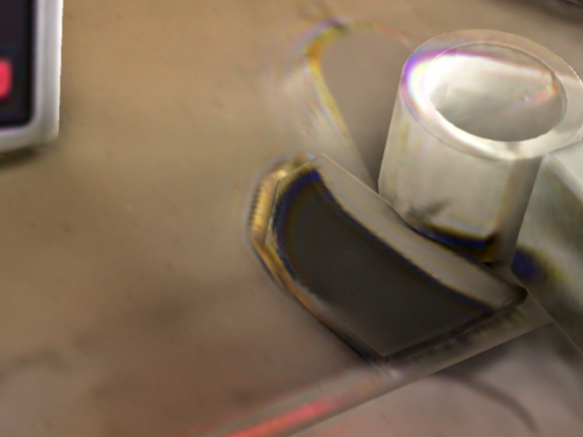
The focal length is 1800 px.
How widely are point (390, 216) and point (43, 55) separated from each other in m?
0.089

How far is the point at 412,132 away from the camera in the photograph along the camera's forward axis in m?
0.407

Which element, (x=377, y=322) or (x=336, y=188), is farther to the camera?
(x=336, y=188)

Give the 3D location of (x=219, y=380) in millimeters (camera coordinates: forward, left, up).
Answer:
(393, 16, -35)

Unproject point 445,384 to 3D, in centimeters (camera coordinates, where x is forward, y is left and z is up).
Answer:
(38.6, -3.3, -3.6)

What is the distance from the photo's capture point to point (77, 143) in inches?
17.19

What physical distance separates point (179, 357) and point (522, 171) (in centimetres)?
8.7

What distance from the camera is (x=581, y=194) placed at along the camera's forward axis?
377 mm

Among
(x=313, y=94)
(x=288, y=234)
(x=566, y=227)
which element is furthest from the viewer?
(x=313, y=94)

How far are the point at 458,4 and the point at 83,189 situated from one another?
0.410 feet

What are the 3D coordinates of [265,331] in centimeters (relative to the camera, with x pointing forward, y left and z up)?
(40.3, 0.6, -2.5)

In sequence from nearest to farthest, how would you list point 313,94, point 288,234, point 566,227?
point 566,227, point 288,234, point 313,94

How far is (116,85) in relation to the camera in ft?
1.483

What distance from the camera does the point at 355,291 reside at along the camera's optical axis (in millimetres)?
407

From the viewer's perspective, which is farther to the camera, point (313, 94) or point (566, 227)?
point (313, 94)

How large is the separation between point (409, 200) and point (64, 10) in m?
0.112

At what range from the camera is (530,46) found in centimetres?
42.5

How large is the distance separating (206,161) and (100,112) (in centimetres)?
3.0

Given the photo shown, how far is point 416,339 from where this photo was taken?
400mm

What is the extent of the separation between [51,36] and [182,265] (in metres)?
0.060

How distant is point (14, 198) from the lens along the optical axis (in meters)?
0.422

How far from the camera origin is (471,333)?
0.410 metres

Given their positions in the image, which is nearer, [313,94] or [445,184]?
[445,184]
